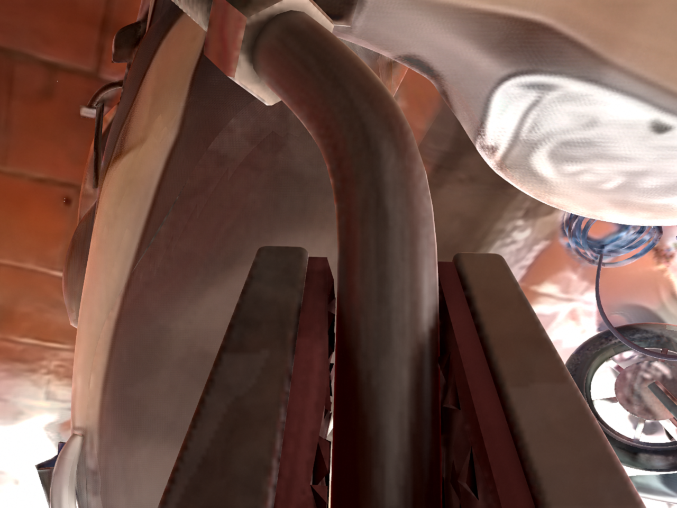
Seen from the camera, the point at column 292, row 256 lies at a depth of 6.9cm.
The distance from the camera to the point at column 524, row 31 is 25.5cm.
The point at column 360, row 114 sits 6.4cm from the camera.
Measured from the camera, the point at column 491, row 126 is 30.8cm away.
The camera is separated from the point at column 652, row 47 by 24.9cm.
